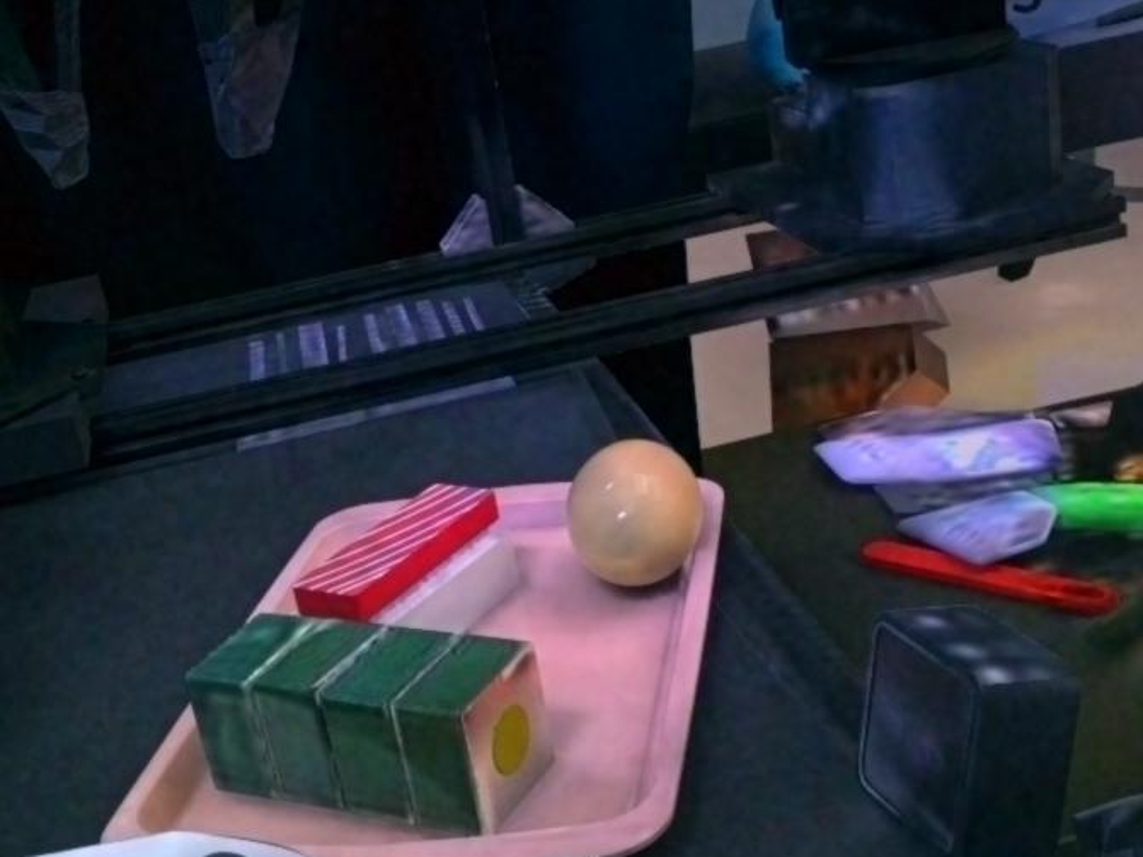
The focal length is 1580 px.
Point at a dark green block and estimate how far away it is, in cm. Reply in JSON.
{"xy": [217, 677], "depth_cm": 41.7}
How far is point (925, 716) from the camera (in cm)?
35.4
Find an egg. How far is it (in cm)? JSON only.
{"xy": [639, 496], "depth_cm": 48.2}
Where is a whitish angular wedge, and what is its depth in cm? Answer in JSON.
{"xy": [1031, 517], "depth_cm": 98.8}
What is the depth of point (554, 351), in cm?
73.5
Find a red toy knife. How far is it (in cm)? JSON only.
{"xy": [1039, 588], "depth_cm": 94.6}
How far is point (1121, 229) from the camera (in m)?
0.766
